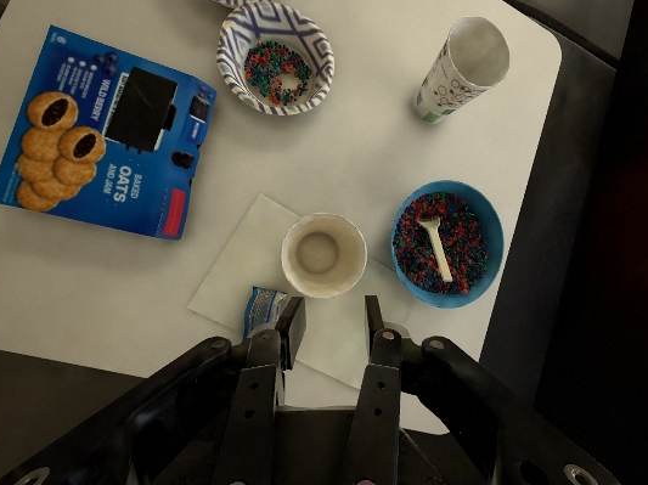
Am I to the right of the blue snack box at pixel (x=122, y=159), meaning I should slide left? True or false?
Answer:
True.
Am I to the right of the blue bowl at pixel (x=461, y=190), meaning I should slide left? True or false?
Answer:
False.
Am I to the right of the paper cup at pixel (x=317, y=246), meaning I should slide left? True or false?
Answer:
True.
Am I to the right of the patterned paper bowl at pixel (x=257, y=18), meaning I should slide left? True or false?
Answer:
True.
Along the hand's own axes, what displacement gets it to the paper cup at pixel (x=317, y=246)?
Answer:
4.0 cm to the left; 1.5 cm down; 20.0 cm forward.
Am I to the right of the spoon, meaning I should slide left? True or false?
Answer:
False.
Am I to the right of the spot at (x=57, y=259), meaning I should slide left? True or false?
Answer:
True.
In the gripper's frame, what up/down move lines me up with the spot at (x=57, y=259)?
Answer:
1.5 cm down.
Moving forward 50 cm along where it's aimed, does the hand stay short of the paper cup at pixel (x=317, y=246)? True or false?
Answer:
False.
